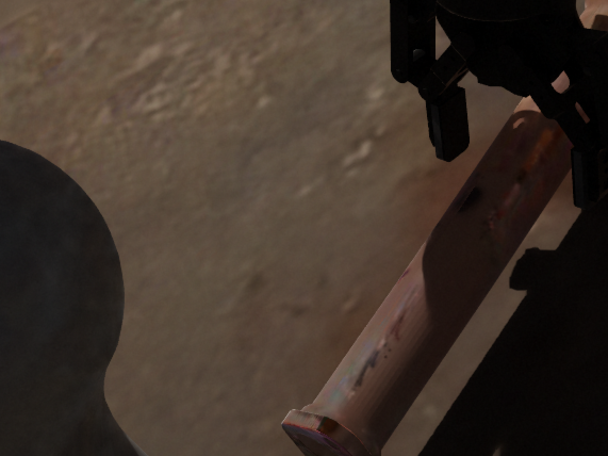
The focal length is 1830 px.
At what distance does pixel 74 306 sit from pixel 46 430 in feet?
0.182

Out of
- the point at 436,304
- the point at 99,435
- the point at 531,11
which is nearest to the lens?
the point at 99,435

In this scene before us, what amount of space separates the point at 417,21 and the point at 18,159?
369 millimetres

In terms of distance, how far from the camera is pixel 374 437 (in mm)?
931

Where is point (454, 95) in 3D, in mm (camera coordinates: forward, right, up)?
(991, 81, 72)

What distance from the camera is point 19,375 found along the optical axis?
0.630m

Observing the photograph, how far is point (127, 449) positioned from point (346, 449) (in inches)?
6.93

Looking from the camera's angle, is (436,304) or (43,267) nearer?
(43,267)

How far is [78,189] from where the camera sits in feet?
2.178

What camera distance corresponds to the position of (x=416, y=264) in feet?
3.149

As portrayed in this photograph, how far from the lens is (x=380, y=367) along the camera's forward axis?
935 mm

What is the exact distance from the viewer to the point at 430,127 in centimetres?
100.3

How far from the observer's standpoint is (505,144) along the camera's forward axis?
976mm

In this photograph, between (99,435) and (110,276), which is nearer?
(110,276)

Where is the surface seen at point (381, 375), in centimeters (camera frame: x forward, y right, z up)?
(93.4, 4.0, -7.5)

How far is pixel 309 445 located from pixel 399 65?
0.209 m

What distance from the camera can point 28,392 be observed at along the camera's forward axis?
2.091ft
